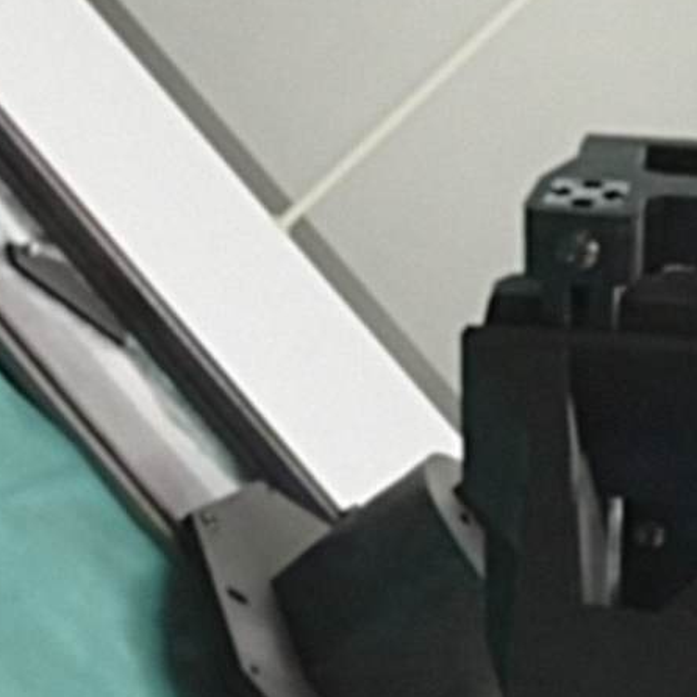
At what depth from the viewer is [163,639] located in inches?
24.94

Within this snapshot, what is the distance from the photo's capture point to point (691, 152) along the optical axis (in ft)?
0.814

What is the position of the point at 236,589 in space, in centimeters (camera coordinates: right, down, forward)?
(-4.1, 8.9, 63.9)

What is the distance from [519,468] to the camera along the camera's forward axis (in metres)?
0.223

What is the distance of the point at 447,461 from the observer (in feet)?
2.253

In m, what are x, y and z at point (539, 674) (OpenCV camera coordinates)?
(0.021, 0.036, 0.189)

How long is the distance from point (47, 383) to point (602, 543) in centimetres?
47.3

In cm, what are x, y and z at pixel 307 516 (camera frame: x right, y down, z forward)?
(-1.8, 7.3, 75.3)

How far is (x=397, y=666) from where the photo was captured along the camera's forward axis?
0.619 m

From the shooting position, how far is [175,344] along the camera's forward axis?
32.74 inches

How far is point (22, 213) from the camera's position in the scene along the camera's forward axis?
0.846 m

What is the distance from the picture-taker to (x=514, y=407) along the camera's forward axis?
22.2cm

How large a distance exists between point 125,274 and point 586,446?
0.618m

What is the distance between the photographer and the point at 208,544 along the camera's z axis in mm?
648
